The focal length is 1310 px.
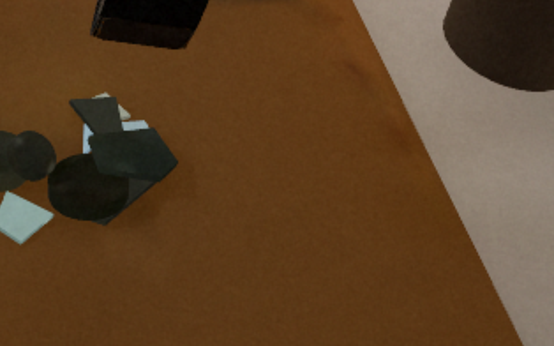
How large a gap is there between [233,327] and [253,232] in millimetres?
40

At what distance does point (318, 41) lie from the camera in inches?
19.99

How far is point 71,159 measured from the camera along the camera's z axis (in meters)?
0.424

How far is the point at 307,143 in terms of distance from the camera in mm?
466

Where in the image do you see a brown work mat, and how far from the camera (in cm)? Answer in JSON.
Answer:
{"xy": [263, 216], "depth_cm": 43.6}

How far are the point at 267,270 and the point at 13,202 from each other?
0.083m

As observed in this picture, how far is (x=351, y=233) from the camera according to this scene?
1.445 ft

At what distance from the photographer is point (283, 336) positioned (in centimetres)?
40.4

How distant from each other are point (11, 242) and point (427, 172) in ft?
0.500

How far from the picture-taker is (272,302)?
1.351 feet

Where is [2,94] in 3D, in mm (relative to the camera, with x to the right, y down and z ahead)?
(-95, -27, 447)

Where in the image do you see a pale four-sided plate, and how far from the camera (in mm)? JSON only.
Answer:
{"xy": [9, 221], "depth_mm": 406}

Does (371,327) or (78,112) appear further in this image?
(78,112)

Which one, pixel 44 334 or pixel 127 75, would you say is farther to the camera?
pixel 127 75

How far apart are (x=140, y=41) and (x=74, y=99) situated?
9.0cm

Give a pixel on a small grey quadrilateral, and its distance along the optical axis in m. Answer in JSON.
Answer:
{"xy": [106, 113], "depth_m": 0.446}

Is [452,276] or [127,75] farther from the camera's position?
[127,75]

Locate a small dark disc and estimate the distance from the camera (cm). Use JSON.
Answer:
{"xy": [106, 195], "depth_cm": 41.2}

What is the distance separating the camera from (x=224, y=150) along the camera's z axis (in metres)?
0.454

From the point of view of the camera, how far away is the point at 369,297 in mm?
423

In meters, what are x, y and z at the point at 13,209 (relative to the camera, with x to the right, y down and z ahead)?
(-0.083, 0.011, 0.410)
